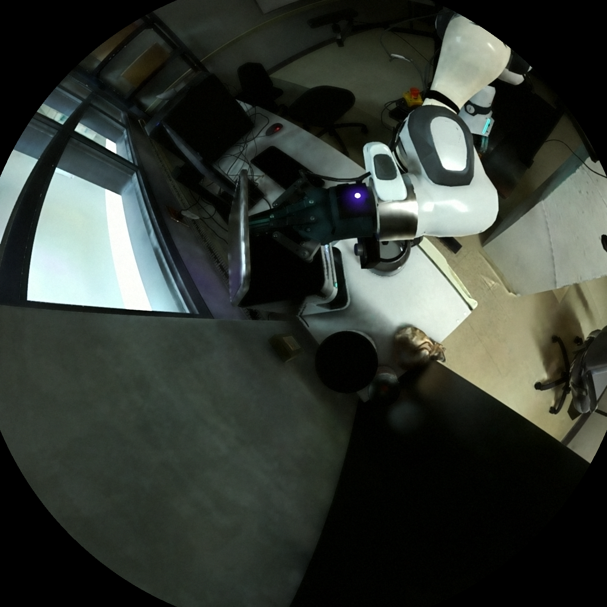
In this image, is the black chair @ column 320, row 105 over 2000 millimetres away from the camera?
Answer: No
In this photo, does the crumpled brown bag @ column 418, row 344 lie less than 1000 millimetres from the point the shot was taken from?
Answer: Yes
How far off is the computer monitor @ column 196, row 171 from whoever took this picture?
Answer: The depth is 737 millimetres.
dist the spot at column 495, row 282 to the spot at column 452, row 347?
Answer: That's roughly 593 millimetres.
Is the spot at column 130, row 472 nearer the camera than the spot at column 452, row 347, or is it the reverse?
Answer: The spot at column 130, row 472 is closer.
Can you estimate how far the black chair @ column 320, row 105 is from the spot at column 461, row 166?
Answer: The distance is about 1702 millimetres.
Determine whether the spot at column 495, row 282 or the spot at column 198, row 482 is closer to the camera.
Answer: Going with the spot at column 198, row 482.
